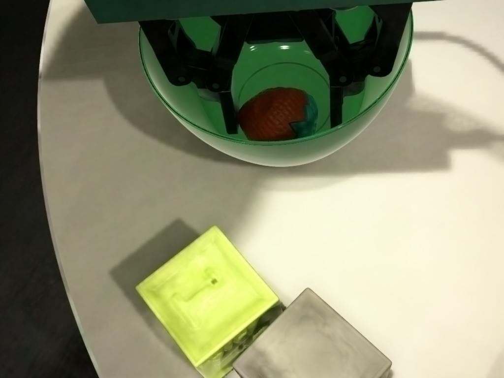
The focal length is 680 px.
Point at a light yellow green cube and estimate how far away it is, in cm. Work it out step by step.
Position in the image: (225, 304)
Edge pixels: (171, 337), (255, 271)
Size in the image = √((255 - 171)² + (337 - 271)²) = 107 px
True size ≈ 5.3 cm
Distance = focal length · true size / size in the image = 680 · 5.3 / 107 = 33.7 cm
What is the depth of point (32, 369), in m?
1.152
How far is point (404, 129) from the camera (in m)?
0.434
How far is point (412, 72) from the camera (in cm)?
45.2
